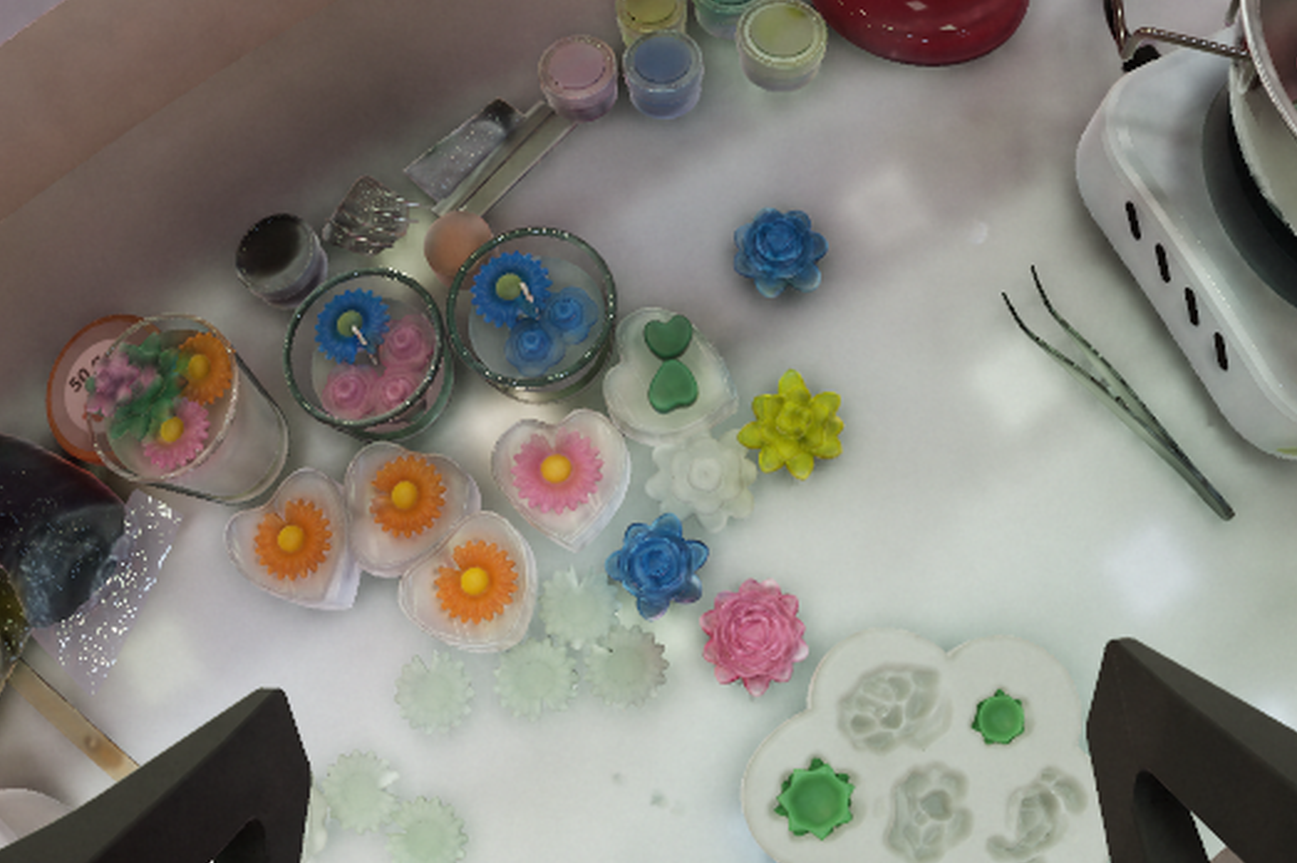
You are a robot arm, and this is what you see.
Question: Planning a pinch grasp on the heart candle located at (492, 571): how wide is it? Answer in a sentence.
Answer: For the heart candle located at (492, 571), the width is 0.044 m.

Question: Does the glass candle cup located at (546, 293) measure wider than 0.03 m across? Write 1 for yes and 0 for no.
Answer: 1

